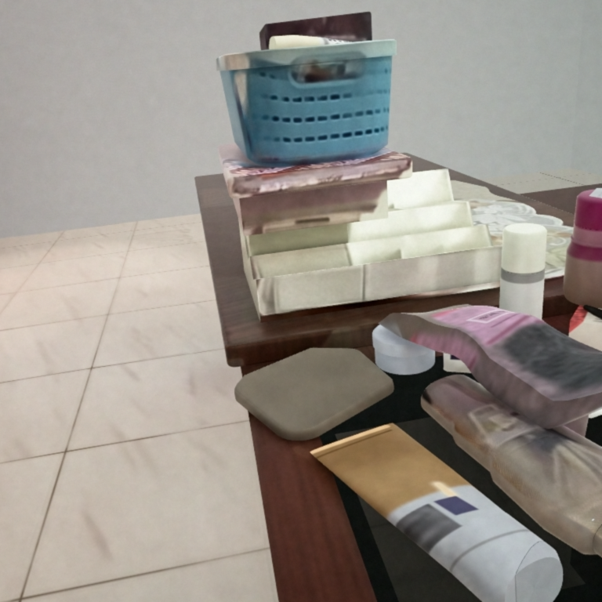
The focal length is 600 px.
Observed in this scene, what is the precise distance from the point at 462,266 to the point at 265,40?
28.8cm

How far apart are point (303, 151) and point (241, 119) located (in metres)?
0.065

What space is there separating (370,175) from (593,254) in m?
0.206

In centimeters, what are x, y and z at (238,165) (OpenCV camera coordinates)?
(-5.8, -12.7, 56.7)

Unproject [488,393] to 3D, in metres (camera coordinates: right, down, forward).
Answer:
(0.132, 0.065, 0.424)

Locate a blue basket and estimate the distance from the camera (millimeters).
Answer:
(313, 65), 505 millimeters

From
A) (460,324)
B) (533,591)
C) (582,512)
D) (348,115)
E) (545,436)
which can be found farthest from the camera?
(348,115)

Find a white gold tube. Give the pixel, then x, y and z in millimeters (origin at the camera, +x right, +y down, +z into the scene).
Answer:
(462, 523), at (83, 114, 309)

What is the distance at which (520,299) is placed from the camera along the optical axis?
0.514 m

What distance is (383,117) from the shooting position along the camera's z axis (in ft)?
1.774

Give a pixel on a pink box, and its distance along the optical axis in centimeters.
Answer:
(273, 209), 57.3 centimeters

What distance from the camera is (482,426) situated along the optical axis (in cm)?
38.8

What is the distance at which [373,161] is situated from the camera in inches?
20.63

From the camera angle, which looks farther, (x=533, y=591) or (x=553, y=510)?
(x=553, y=510)

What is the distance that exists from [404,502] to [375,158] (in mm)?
310

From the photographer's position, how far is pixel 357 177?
20.63 inches

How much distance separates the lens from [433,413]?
0.433 metres

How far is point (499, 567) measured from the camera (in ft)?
0.915

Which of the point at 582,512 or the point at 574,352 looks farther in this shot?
the point at 574,352

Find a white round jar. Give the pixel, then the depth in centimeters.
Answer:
(394, 365), 52.4 centimeters

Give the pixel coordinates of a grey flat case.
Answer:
(291,394)

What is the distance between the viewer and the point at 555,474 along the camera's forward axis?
33.3cm
